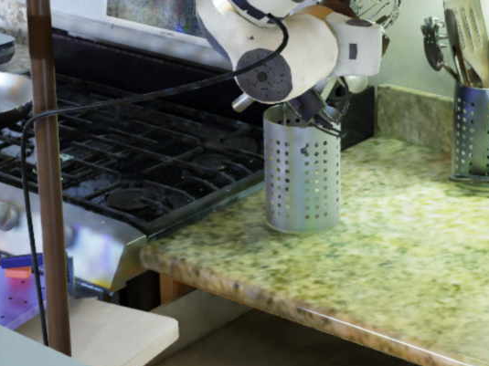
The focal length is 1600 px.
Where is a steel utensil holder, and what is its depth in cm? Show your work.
Pixel: (306, 208)
Endpoints: (265, 169), (340, 169)
Size in the image = 340 - 265 = 75 px
Real size ~ 11.8 cm
Distance = focal length * real size / size in the image = 1600 * 11.8 / 75 = 251.7 cm
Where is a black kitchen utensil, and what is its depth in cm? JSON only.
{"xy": [430, 47], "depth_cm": 267.0}
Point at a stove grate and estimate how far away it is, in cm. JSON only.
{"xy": [151, 226], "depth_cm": 251.1}
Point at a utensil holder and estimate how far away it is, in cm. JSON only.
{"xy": [472, 133], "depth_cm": 267.0}
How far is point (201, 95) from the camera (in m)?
3.020
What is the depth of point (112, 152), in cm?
290.9
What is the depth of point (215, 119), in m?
2.959
